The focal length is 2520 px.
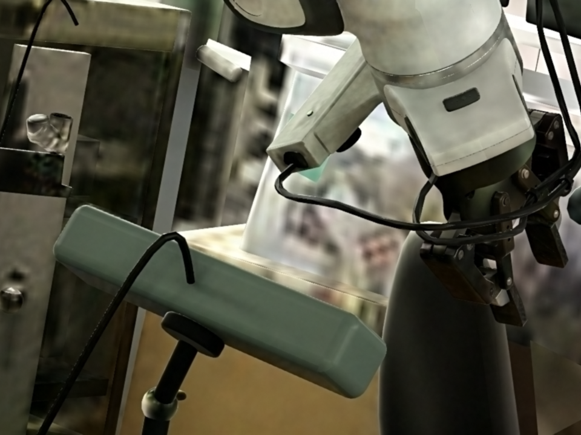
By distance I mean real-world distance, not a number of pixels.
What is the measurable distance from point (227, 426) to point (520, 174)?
1977mm

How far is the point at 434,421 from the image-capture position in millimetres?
2840

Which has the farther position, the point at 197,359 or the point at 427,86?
the point at 197,359

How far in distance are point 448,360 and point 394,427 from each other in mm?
110

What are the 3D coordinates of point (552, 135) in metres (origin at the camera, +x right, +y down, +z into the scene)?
(0.168, -0.053, 1.614)

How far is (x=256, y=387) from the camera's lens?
3.489 m

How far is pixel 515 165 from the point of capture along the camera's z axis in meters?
1.544

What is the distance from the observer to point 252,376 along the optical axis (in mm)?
3493

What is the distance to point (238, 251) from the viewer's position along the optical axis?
11.714ft

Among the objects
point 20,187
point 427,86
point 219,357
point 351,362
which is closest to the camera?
point 351,362

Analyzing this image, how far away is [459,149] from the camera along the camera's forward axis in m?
1.463

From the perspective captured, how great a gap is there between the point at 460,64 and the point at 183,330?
427 millimetres

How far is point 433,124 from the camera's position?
1474mm

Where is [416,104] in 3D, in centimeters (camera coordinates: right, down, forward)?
(7.4, -6.7, 148.5)

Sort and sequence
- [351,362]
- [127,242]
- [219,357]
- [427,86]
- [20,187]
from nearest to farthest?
[351,362], [127,242], [427,86], [20,187], [219,357]

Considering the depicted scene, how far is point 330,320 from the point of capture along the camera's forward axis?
1.063 meters

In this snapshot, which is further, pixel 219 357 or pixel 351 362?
pixel 219 357

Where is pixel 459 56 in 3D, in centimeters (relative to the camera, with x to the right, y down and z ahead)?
(9.9, -9.5, 147.8)

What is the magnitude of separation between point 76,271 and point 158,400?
0.233 feet

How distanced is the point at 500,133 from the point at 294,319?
1.371 ft

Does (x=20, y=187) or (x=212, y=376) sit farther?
(x=212, y=376)

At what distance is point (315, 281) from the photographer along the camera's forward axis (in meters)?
3.441

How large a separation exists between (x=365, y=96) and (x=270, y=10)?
0.095 meters
